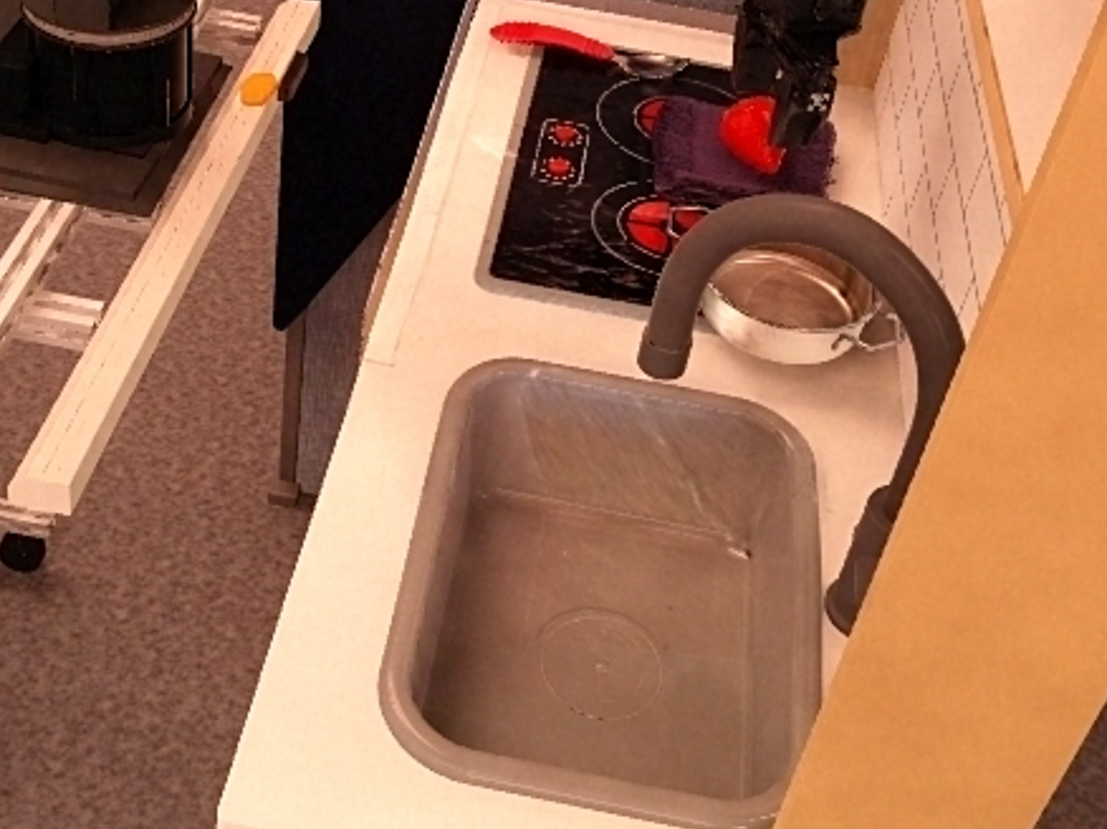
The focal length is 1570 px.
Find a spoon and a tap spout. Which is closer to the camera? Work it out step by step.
Spoon: pixel (595, 49), depth ≈ 103.8 cm
Tap spout: pixel (908, 294), depth ≈ 60.0 cm
Comparison: 60.0 < 103.8
Answer: tap spout
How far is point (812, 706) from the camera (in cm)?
64.7
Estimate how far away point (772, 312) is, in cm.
85.1
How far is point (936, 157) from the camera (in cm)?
84.2
